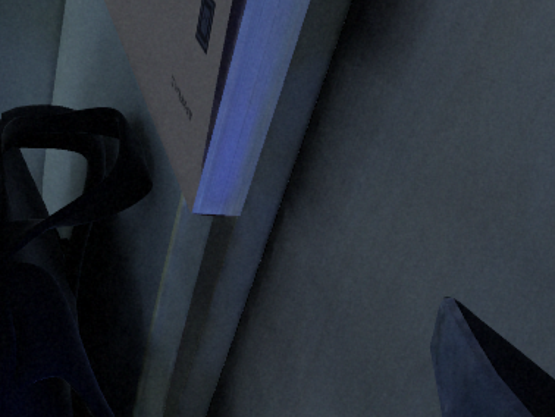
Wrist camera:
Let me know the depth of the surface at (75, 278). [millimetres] Roughly 442 mm.
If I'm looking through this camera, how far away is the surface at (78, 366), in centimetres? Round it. Roughly 27 cm.
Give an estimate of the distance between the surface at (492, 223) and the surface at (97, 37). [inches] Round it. Roughly 14 in.
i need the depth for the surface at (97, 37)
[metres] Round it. Roughly 0.47 m.
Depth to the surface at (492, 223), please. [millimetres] Roughly 204 mm.
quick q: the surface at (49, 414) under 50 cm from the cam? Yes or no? Yes.
